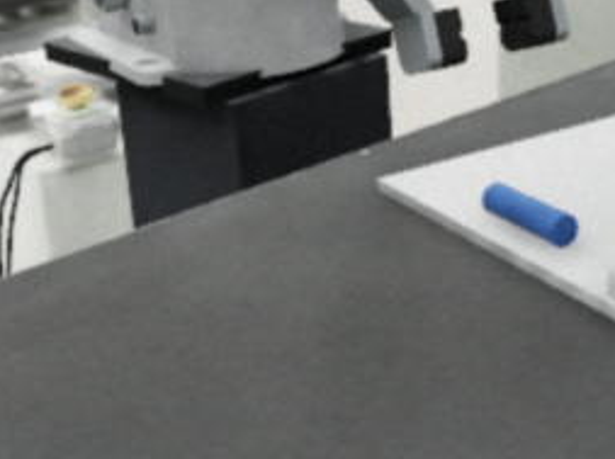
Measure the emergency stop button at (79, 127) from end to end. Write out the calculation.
Real size ≈ 8.3 cm
Edges: (72, 85), (84, 155)
Apparent size = sqrt((84 - 72)^2 + (155 - 85)^2) = 71 px
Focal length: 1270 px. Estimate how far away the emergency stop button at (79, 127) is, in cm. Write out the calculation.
Depth = focal length * real size / apparent size = 1270 * 8.3 / 71 = 148.5 cm
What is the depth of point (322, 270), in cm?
56.8
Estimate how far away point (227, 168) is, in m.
0.85
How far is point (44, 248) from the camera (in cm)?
149.2
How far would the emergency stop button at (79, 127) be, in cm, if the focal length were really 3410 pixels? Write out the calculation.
Depth = focal length * real size / apparent size = 3410 * 8.3 / 71 = 398.6 cm
